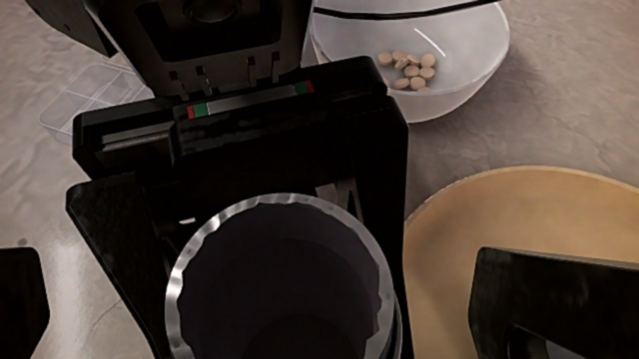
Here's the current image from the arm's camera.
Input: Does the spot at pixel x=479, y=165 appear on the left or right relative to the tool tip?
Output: Right, no doubt.
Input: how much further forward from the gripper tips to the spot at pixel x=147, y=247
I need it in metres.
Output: It's 0.040m.
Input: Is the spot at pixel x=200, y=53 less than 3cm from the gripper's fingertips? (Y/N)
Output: N
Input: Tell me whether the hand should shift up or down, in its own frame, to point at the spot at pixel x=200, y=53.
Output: In gripper coordinates, pointing straight at the spot at pixel x=200, y=53 requires the gripper to move up.
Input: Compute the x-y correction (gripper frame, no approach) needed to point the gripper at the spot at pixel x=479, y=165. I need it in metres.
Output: It's 0.118m to the right and 0.032m down in the gripper's frame.
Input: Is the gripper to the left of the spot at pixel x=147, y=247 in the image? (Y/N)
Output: N
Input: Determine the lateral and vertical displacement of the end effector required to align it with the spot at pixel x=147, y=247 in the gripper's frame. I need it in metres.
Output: The in-plane displacement from the gripper axis to the spot at pixel x=147, y=247 amounts to 0.036m to the left and 0.012m down.
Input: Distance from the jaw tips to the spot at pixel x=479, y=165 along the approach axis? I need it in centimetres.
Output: I'd say 21.3cm.
